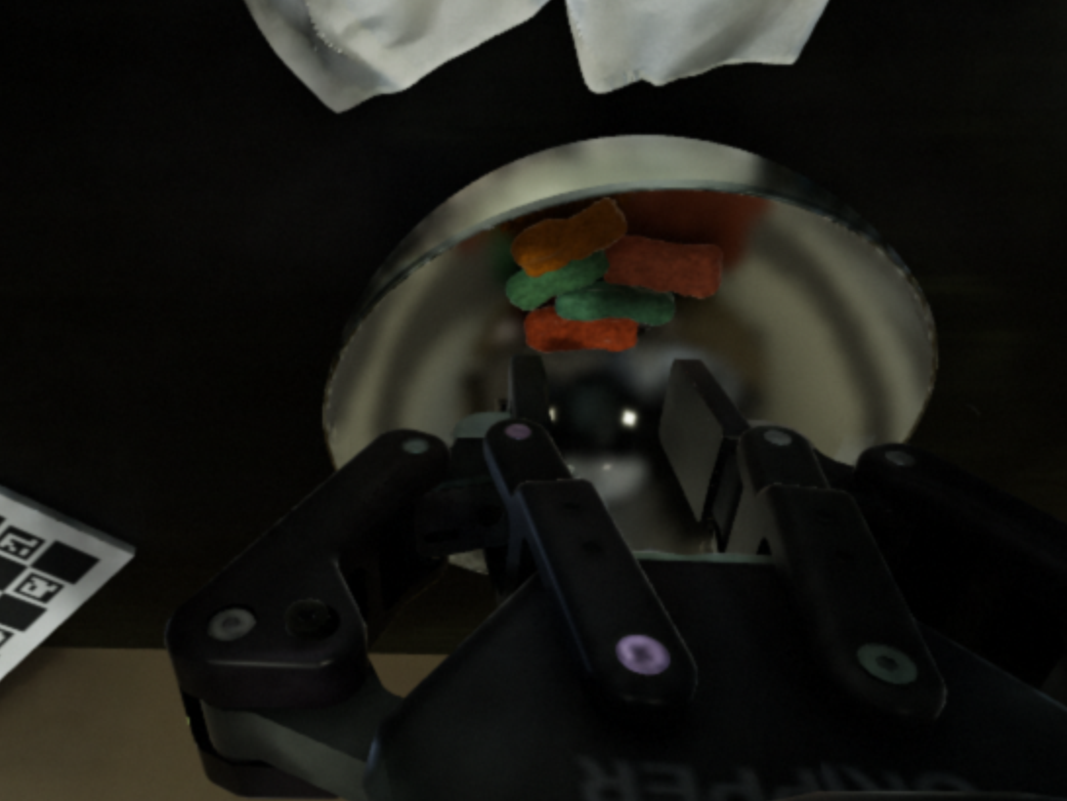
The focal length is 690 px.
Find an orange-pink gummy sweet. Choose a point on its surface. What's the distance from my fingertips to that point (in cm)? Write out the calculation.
Where the fingertips would meet: pixel (599, 391), depth ≈ 16.9 cm
Orange-pink gummy sweet: pixel (630, 266), depth ≈ 17.3 cm
Ahead = object depth - fingertip depth = 17.3 - 16.9 = 0.4 cm
Right of the fingertips ≈ 0.8 cm
Down from the fingertips ≈ -3.2 cm
Straight-line distance = sqrt(ahead^2 + right^2 + down^2) = sqrt(0.4^2 + 0.8^2 + (-3.2)^2) = 3.3 cm
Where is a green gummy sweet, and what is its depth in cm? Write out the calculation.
Location: (532, 292)
Edge pixels: (508, 298), (605, 254)
Apparent size = sqrt((605 - 508)^2 + (298 - 254)^2) = 107 px
Actual size ≈ 2.7 cm
Depth = focal length * actual size / apparent size = 690 * 2.7 / 107 = 17.4 cm
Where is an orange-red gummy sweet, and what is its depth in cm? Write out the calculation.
Location: (602, 335)
Edge pixels: (526, 330), (636, 330)
Apparent size = 636 - 526 = 110 px
Actual size ≈ 3.0 cm
Depth = focal length * actual size / apparent size = 690 * 3.0 / 110 = 18.8 cm
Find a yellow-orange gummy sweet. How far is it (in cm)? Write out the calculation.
Location: (530, 245)
Edge pixels: (514, 260), (622, 213)
Apparent size = sqrt((622 - 514)^2 + (260 - 213)^2) = 118 px
Actual size ≈ 2.7 cm
Depth = focal length * actual size / apparent size = 690 * 2.7 / 118 = 15.8 cm
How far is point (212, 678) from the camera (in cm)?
8.0
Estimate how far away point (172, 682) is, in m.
0.390
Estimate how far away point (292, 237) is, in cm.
17.9
